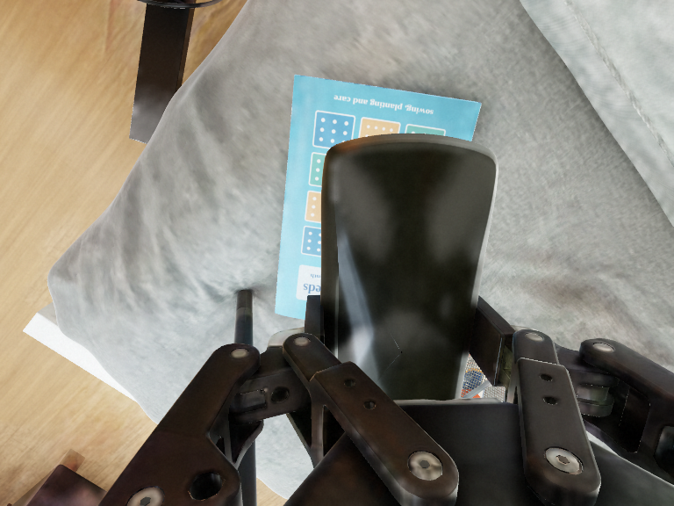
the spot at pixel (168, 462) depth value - 72 mm
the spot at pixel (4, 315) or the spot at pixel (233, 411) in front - the spot at pixel (233, 411)
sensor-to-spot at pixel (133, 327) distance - 474 mm
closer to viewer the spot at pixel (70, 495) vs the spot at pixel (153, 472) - the spot at pixel (153, 472)
